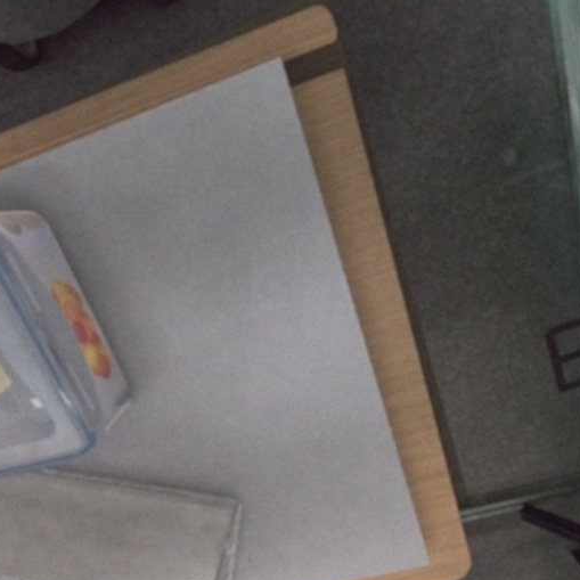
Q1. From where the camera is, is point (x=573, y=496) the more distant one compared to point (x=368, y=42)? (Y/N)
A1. Y

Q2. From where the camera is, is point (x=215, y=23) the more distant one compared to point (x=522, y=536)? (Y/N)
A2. N

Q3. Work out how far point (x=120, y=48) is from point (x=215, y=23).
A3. Approximately 20.8 cm

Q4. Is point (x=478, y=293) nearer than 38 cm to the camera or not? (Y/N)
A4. N

